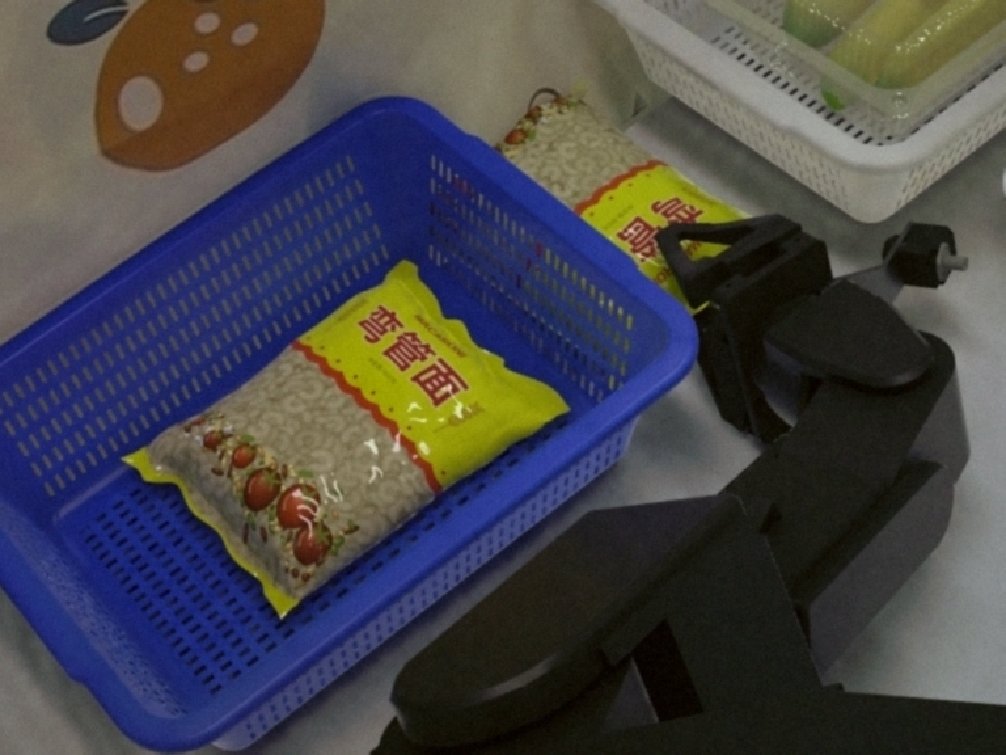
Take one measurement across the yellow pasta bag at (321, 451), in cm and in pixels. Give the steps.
Physical size ≈ 17.9 cm
Edges: (214, 529), (473, 342)
Apparent size = √((473 − 214)² + (529 − 342)²) = 319 px
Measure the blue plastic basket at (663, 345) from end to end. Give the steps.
Physical size ≈ 35.5 cm
Edges: (24, 620), (563, 203)
Apparent size = √((563 − 24)² + (620 − 203)²) = 681 px
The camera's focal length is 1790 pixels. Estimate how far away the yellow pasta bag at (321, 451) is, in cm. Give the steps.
Depth = focal length × physical size ÷ apparent size = 1790 × 17.9 ÷ 319 = 100.4 cm
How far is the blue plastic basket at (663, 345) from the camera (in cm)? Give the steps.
Depth = focal length × physical size ÷ apparent size = 1790 × 35.5 ÷ 681 = 93.3 cm
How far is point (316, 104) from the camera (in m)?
1.001
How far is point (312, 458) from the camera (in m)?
0.963
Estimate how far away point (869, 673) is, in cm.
87.9
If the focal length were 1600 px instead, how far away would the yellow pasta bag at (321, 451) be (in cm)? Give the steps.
Depth = focal length × physical size ÷ apparent size = 1600 × 17.9 ÷ 319 = 89.8 cm
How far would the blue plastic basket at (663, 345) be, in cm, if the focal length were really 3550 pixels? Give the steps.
Depth = focal length × physical size ÷ apparent size = 3550 × 35.5 ÷ 681 = 185.1 cm
